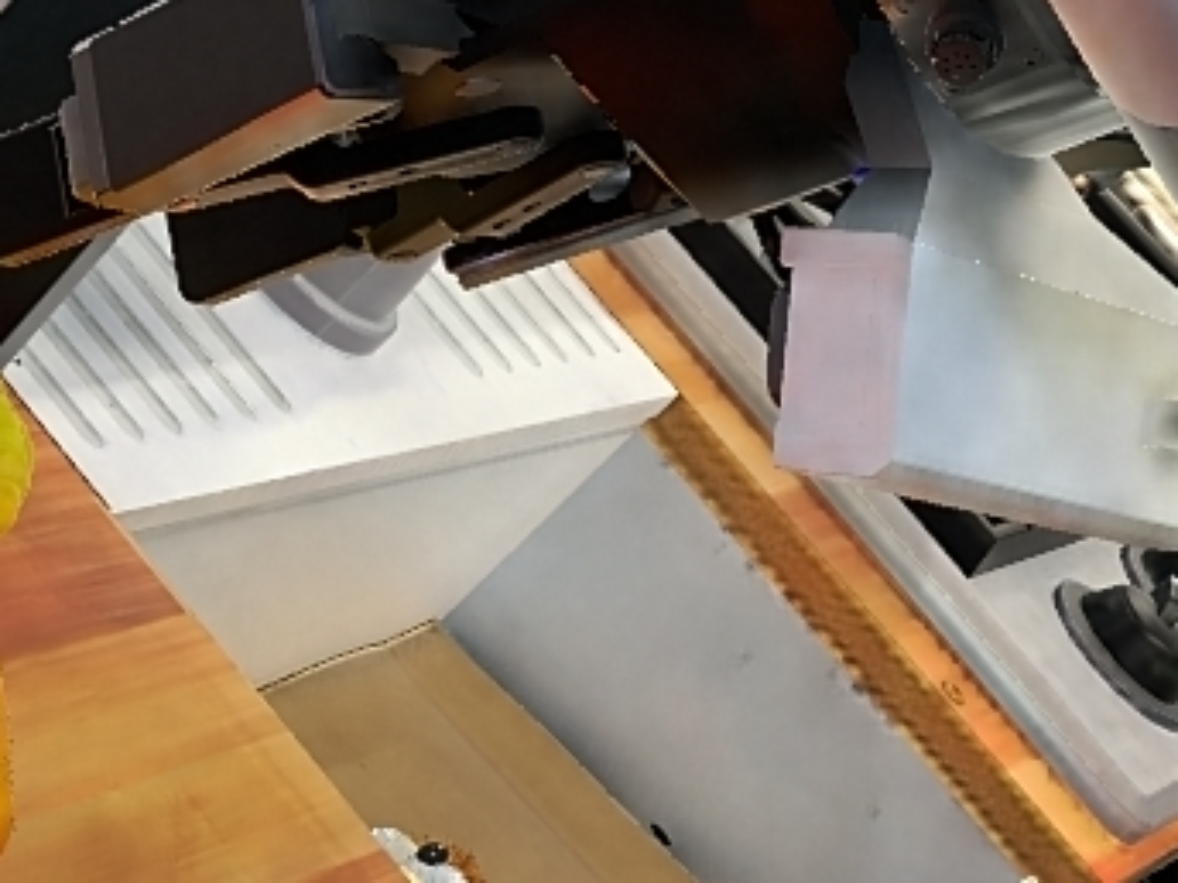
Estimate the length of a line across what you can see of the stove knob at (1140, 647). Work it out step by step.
Actual size ≈ 3.0 cm
Edges: (1130, 585), (1148, 694)
Size in pixels = √((1148 − 1130)² + (694 − 585)²) = 110 px
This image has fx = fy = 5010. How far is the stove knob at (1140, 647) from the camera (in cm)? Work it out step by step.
Distance = focal length × actual size / size in pixels = 5010 × 3.0 / 110 = 136.6 cm
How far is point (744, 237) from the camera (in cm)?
136.9
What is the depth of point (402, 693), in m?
1.264
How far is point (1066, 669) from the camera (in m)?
1.292
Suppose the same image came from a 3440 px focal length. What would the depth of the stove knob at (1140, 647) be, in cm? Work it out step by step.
Distance = focal length × actual size / size in pixels = 3440 × 3.0 / 110 = 93.8 cm
